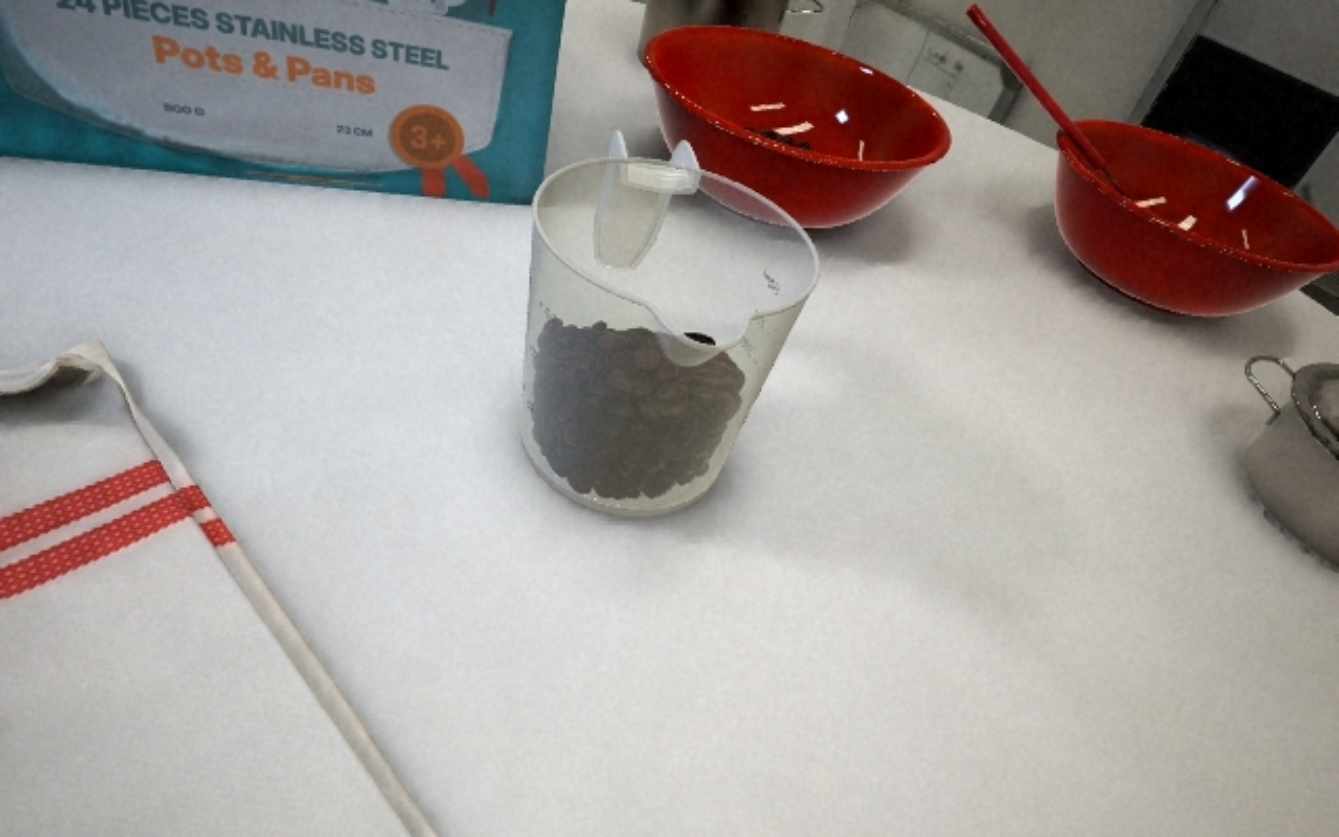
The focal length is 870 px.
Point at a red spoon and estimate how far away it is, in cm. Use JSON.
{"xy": [1099, 164], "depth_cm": 48.6}
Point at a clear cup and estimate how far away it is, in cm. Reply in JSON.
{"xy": [622, 287], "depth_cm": 29.9}
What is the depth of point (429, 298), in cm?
33.7
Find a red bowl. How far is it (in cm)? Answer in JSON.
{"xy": [1222, 252], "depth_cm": 41.6}
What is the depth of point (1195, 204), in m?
0.537
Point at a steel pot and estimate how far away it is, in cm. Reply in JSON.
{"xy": [1302, 499], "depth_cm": 34.4}
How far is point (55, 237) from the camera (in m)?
0.312
